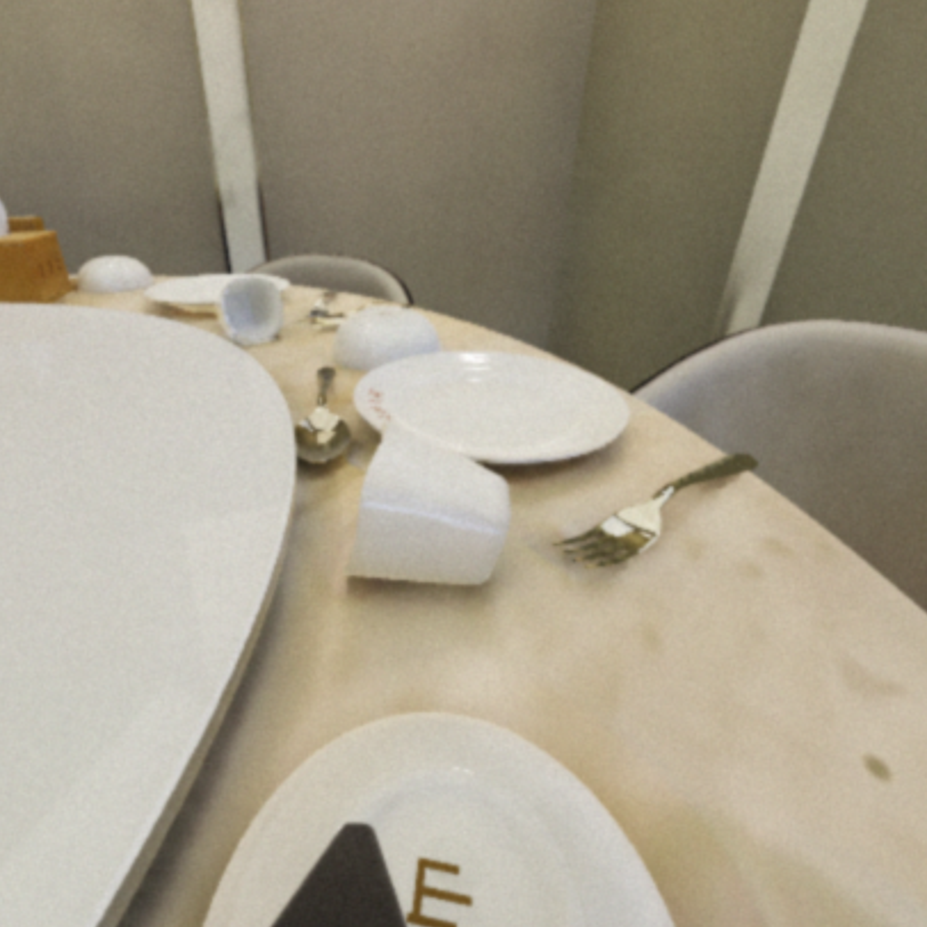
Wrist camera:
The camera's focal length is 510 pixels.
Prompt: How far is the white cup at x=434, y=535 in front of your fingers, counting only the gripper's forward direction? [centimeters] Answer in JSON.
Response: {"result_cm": 13.8}

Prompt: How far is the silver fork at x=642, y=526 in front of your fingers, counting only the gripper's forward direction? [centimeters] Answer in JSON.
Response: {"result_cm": 19.6}

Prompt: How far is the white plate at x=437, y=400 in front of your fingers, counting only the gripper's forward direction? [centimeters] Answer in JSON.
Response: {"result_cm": 34.1}

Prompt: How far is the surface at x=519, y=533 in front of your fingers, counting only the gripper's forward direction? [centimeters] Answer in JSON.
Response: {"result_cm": 19.8}

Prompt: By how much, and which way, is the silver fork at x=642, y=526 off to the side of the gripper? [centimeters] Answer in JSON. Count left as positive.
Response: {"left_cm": -13.8}

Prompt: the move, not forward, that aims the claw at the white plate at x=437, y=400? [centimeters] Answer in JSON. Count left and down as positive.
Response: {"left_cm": -4.0, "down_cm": -8.9}

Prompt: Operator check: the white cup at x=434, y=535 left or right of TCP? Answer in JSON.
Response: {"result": "right"}

